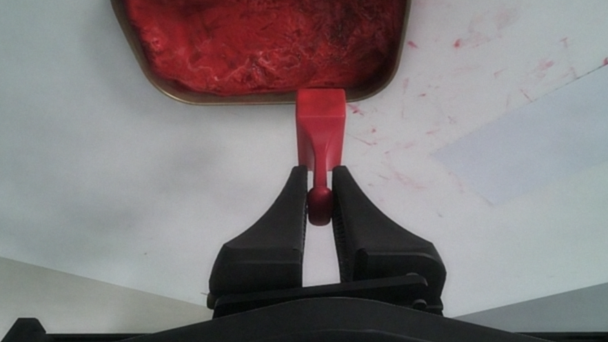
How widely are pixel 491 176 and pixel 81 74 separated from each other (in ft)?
0.998

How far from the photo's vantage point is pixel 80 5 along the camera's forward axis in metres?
0.189

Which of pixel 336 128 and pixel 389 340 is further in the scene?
pixel 336 128

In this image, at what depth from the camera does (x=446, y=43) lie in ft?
0.665

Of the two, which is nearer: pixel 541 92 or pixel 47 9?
pixel 47 9

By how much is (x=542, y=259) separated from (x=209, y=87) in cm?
42.7

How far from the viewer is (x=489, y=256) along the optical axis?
16.81 inches

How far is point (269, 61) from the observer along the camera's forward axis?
0.202 m

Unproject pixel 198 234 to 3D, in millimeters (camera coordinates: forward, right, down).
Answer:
(391, -111, 66)

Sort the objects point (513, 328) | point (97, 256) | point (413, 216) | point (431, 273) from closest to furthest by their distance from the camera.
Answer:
point (431, 273)
point (413, 216)
point (97, 256)
point (513, 328)

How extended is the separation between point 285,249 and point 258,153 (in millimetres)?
194

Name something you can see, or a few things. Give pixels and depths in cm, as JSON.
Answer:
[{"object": "paper", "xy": [544, 136], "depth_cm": 26.1}, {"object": "red stamp", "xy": [325, 123], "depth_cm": 15.4}]

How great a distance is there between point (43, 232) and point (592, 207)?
1.779 ft

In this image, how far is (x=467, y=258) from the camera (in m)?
0.431

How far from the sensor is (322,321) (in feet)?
0.231

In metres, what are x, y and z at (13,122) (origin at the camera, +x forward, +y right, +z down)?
(0.258, -0.202, -0.034)

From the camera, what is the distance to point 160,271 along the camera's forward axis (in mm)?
475

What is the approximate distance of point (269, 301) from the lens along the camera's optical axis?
8.8 centimetres
